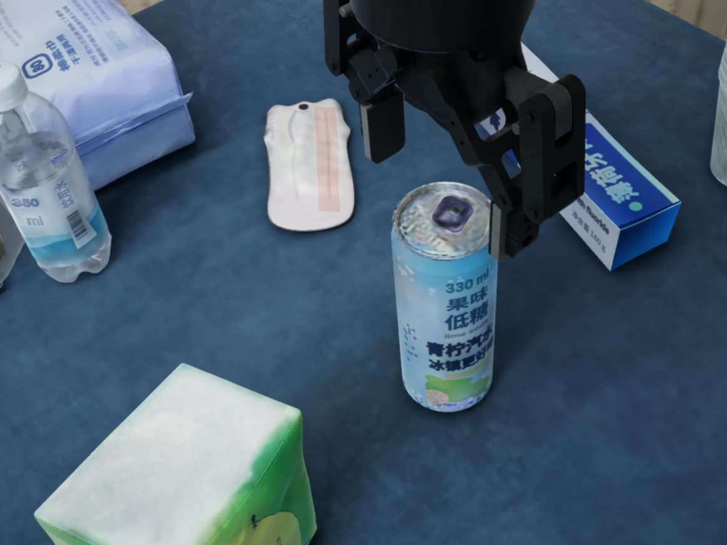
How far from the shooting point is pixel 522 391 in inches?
22.37

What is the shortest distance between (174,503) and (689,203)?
0.435 metres

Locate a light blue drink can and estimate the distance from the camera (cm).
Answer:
(425, 231), 46.7 cm

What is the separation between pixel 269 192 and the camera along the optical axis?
694 mm

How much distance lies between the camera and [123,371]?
60.1 centimetres

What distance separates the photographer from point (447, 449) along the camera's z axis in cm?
54.6

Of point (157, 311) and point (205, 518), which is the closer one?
point (205, 518)

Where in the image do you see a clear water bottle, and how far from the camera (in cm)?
(17,138), 55.5 cm

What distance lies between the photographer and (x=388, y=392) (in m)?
0.575

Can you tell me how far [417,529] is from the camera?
51.5 cm

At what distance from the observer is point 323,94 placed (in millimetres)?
773

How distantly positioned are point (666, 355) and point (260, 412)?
28.0 centimetres

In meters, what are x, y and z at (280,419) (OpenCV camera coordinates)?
(-0.038, 0.067, 0.423)

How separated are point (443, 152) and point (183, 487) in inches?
15.36

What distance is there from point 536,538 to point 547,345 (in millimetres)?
131

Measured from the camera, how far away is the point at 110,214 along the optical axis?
0.698 meters

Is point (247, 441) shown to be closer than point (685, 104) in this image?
Yes

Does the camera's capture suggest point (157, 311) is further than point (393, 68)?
Yes

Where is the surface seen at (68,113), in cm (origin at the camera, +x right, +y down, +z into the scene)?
(-20.5, -11.0, 64.1)
